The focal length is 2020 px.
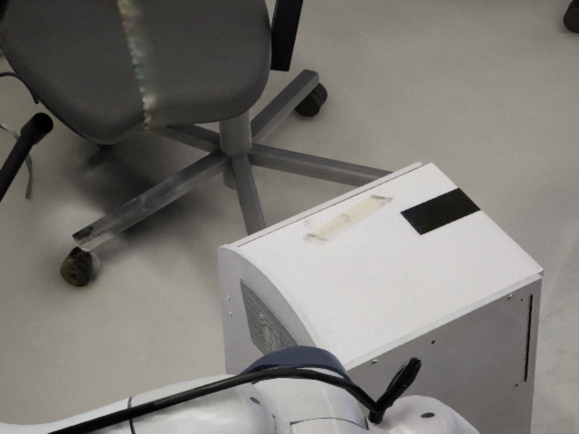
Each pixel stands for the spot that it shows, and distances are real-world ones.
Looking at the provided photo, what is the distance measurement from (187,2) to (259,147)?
15.12 inches

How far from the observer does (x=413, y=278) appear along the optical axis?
2.412 meters

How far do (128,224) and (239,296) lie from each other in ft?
3.849

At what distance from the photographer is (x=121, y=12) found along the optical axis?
335.1 centimetres

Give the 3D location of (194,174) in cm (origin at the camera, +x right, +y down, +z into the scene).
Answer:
(-16.9, -7.5, 362.1)

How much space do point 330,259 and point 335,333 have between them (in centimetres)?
12.4

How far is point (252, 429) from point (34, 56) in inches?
65.53

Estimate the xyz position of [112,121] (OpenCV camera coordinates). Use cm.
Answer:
(-27.9, -15.1, 318.6)

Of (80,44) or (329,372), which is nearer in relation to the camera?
(329,372)

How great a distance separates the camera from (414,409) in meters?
1.827

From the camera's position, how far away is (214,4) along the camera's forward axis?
336.6cm

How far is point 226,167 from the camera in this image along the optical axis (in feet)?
11.959

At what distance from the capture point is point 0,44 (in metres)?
3.399

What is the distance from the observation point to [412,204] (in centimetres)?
251.0

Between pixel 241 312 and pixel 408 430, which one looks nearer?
pixel 408 430

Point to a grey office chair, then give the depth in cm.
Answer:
[111, 94], 320.5 cm

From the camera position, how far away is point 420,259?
2437 millimetres

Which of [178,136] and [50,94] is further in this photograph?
[178,136]
